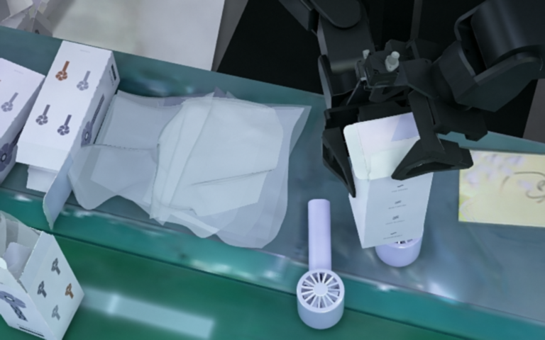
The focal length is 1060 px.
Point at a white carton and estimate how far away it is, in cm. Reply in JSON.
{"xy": [78, 117], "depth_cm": 135.8}
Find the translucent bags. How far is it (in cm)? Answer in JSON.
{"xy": [201, 178], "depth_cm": 129.5}
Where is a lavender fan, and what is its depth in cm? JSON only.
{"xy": [323, 295], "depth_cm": 123.4}
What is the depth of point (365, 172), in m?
1.087
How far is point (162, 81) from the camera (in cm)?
146.9
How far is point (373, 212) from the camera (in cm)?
114.5
